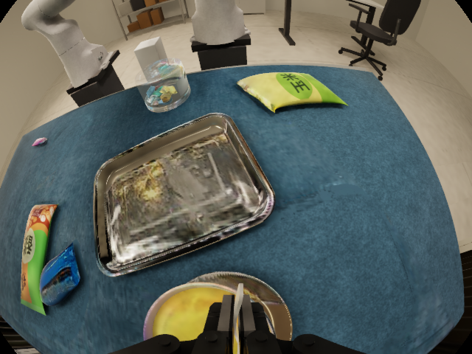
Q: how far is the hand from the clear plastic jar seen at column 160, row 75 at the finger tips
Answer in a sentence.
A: The distance from the fingertips to the clear plastic jar seen at column 160, row 75 is 36.1 cm.
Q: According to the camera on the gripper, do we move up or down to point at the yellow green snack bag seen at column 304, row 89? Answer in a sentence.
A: Per the wrist feed, pointing the jaws at the yellow green snack bag seen at column 304, row 89 needs a move up.
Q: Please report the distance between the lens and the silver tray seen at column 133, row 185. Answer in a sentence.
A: The depth of the silver tray seen at column 133, row 185 is 27.2 cm.
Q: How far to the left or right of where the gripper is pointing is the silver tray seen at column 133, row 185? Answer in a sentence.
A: The TCP must translate sideways to align with the silver tray seen at column 133, row 185, by 15.8 cm left.
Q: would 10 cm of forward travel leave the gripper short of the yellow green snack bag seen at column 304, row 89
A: yes
